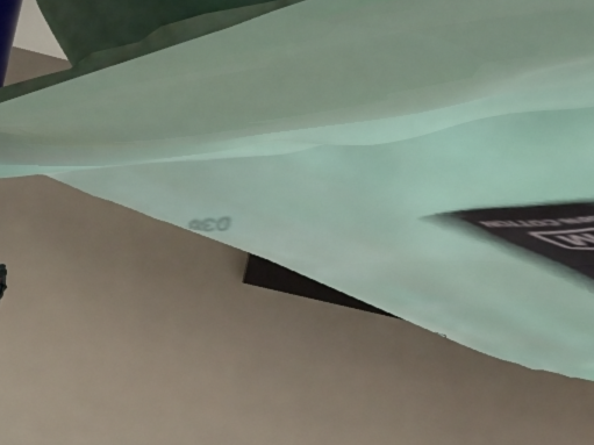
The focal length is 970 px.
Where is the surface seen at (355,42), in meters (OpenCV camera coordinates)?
(0.005, -0.016, 0.087)

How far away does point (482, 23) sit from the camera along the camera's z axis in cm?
8.3

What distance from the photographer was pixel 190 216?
1.033 feet

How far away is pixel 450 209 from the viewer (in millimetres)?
244

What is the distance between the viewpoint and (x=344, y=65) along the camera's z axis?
96mm

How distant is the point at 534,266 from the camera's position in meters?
0.284

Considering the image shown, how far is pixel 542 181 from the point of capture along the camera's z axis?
20.9 centimetres

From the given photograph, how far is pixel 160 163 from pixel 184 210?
5.1cm

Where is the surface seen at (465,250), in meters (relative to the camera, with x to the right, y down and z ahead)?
(0.050, 0.008, 0.285)

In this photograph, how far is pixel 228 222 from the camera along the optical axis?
0.316 m

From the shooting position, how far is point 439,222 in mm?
258

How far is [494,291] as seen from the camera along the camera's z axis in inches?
12.92

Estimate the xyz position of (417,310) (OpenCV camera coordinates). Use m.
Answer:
(0.049, 0.036, 0.390)
